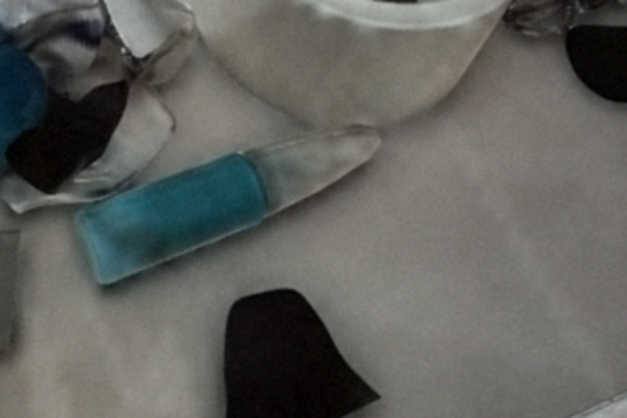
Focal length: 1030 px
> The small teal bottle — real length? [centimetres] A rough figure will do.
Approximately 12 centimeters.
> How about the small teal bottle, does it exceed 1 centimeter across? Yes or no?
Yes.
